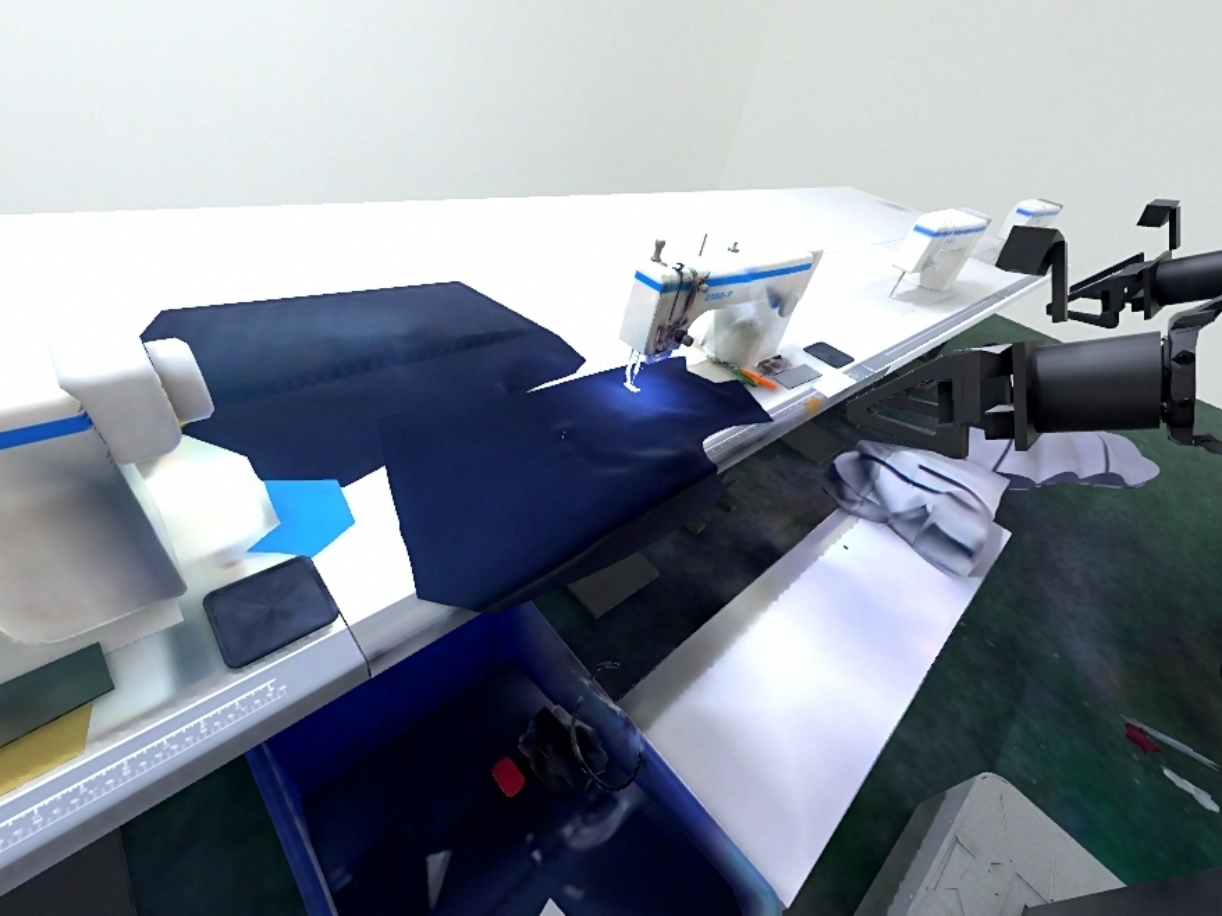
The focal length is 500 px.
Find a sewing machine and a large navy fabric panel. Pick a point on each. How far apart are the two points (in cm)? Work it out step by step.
Sewing machine: at (763, 304), depth ≈ 98.0 cm
Large navy fabric panel: at (546, 471), depth ≈ 72.2 cm
Offset across the image ≈ 51.6 cm
Depth offset = 98.0 - 72.2 = 25.8 cm
Distance = sqrt(offset across the image^2 + depth offset^2) = sqrt(51.6^2 + 25.8^2) = 57.7 cm
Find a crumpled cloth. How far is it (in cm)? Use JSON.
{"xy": [891, 487], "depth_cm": 124.4}
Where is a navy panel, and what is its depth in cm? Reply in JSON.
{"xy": [415, 345], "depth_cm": 87.6}
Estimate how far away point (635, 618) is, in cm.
138.6
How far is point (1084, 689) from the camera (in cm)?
147.7
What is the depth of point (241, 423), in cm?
68.5
